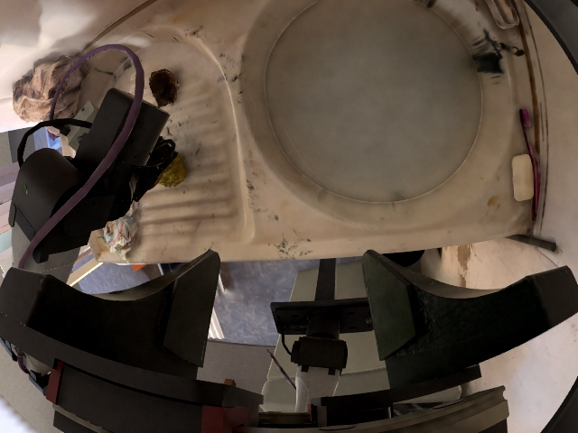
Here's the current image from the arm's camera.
Prompt: Give me the side offset to point <346, 107>, measured from the fingertips.
Response: right by 10.1 cm

Prompt: Estimate how far the small soap bar sits to the left or right of the gripper tips.
Response: right by 40.0 cm

Prompt: How far are the tips of the gripper jaws from the round sink basin at <316, 215>?
Response: 27.5 cm

Prompt: How far must I translate sideways so my jaws align with point <82, 206>?
Response: left by 15.6 cm

Prompt: What's the sideways correction so the jaws line up with point <312, 60>?
Response: right by 4.2 cm

